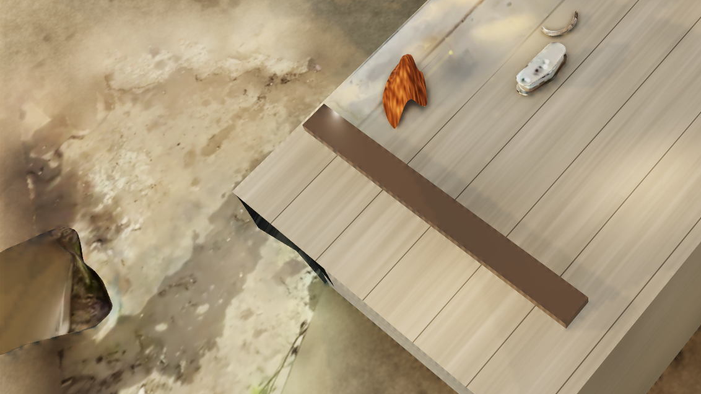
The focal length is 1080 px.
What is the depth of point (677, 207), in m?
1.859
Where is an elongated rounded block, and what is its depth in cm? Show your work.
Position in the image: (542, 66)
Edge pixels: (519, 92), (565, 47)
Apparent span = √((565 − 519)² + (92 − 47)²) = 64 px
Actual span ≈ 12.1 cm
Depth = focal length × actual span / apparent span = 1080 × 12.1 / 64 = 204.2 cm
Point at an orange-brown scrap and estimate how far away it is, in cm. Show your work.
Position in the image: (401, 78)
Edge pixels: (382, 104), (422, 74)
Apparent span = √((422 − 382)² + (104 − 74)²) = 50 px
Actual span ≈ 9.6 cm
Depth = focal length × actual span / apparent span = 1080 × 9.6 / 50 = 207.4 cm
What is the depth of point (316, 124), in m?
2.049
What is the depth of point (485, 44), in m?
2.103
